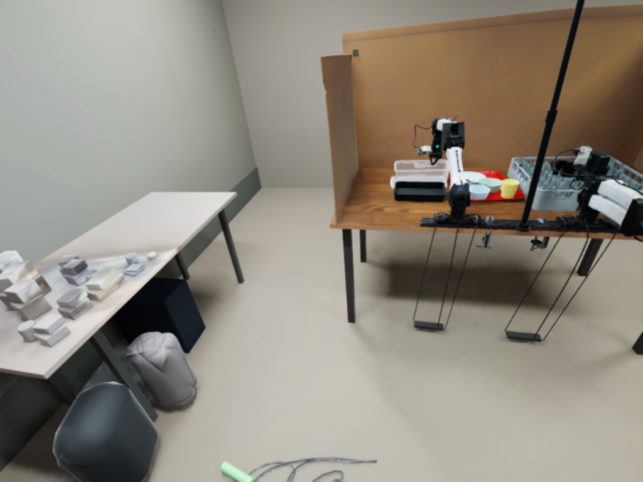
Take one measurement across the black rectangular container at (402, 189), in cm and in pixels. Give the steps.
Actual size ≈ 27.4 cm
Edge pixels: (393, 191), (445, 191)
Size in the image = 445 - 393 = 52 px
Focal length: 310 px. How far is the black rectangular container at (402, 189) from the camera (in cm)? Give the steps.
Depth = focal length * actual size / size in the image = 310 * 27.4 / 52 = 163.3 cm
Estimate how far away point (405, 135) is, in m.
2.01
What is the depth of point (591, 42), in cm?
157.1
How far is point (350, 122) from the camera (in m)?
1.86
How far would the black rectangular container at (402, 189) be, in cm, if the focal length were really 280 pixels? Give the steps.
Depth = focal length * actual size / size in the image = 280 * 27.4 / 52 = 147.5 cm
